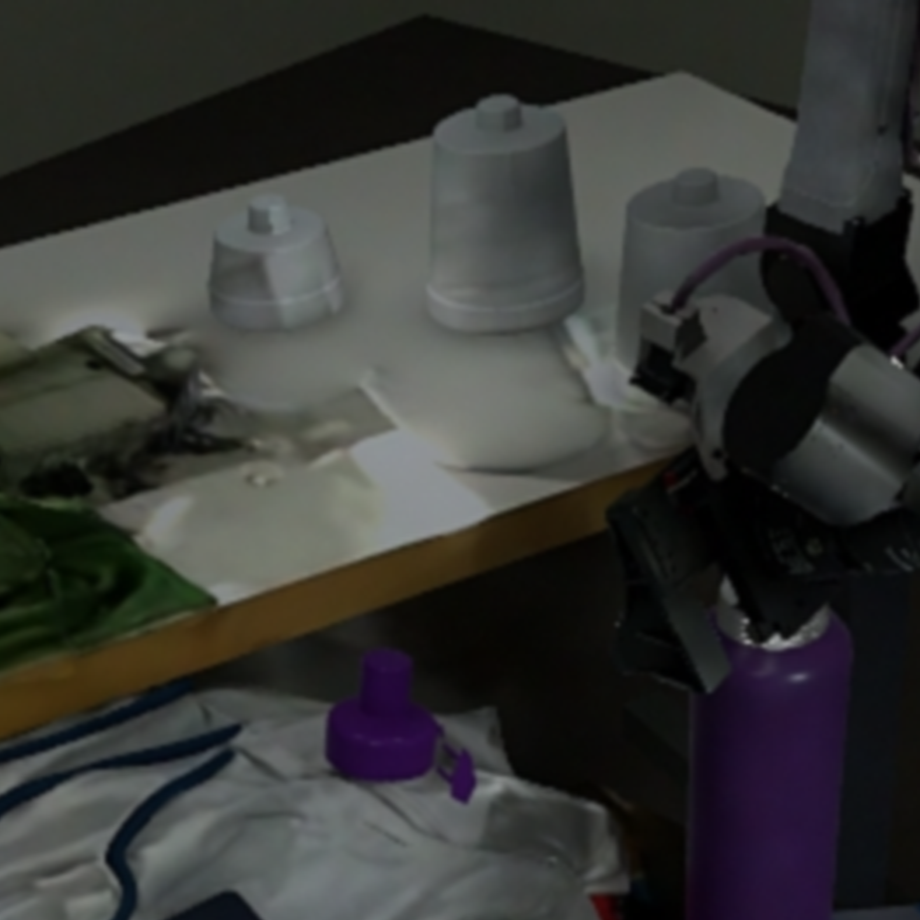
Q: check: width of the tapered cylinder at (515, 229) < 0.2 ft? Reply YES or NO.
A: NO
